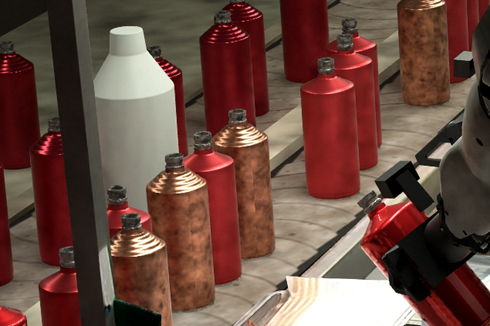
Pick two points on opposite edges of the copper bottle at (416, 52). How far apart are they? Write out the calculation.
Physical size ≈ 7.8 cm
Edge pixels: (399, 53), (448, 51)
Size in pixels = √((448 - 399)² + (53 - 51)²) = 49 px
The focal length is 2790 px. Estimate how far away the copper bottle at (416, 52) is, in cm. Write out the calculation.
Distance = focal length × physical size / size in pixels = 2790 × 7.8 / 49 = 444.1 cm
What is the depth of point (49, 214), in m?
3.83
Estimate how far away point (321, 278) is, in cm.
364.9
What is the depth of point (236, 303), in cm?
367.6
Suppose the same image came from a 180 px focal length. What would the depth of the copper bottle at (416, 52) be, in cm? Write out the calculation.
Distance = focal length × physical size / size in pixels = 180 × 7.8 / 49 = 28.7 cm
